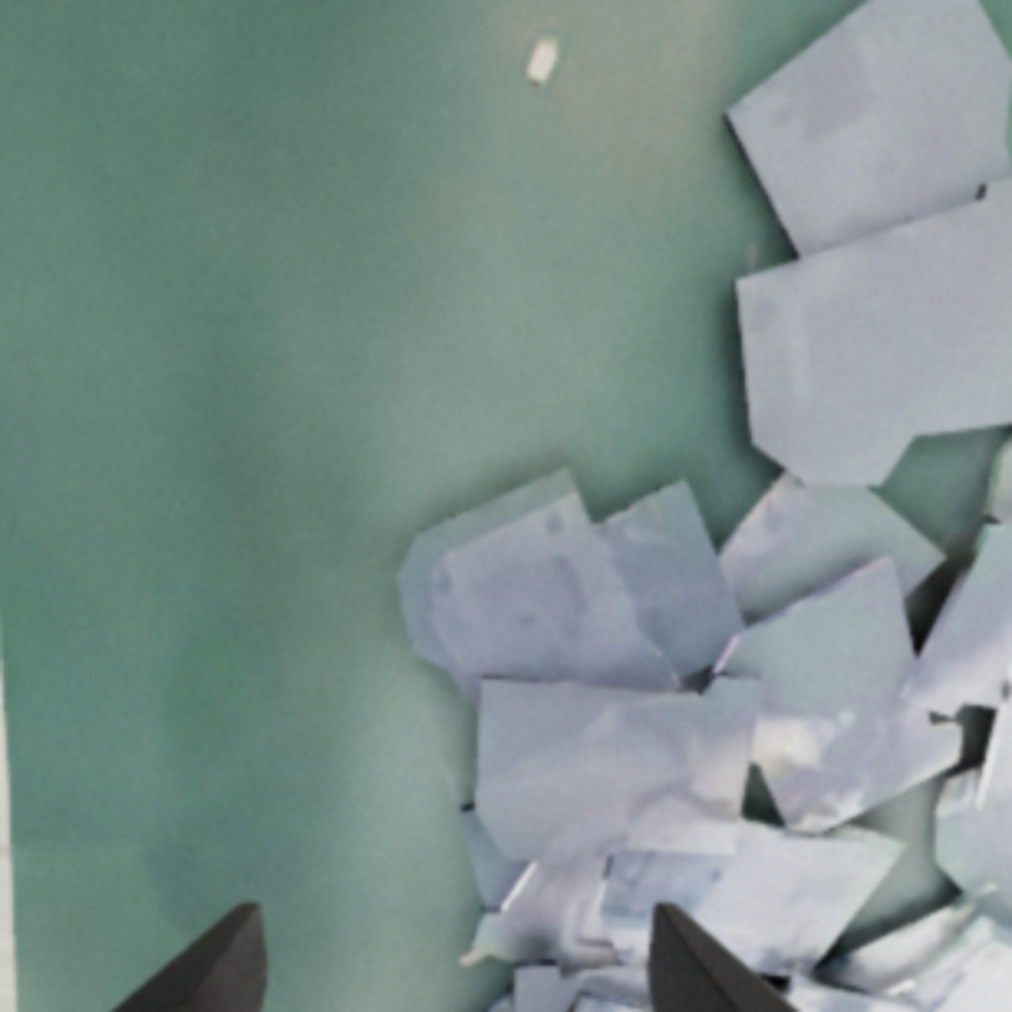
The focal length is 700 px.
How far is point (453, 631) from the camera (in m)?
0.125
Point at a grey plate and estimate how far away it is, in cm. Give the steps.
Location: (858, 403)
Endpoints: (874, 234), (950, 431)
Size in pixels = √((950 − 874)² + (431 − 234)²) = 211 px
True size ≈ 3.4 cm
Distance from the camera = focal length × true size / size in pixels = 700 × 3.4 / 211 = 11.3 cm
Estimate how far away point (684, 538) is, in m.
0.121
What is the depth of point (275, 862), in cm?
14.7
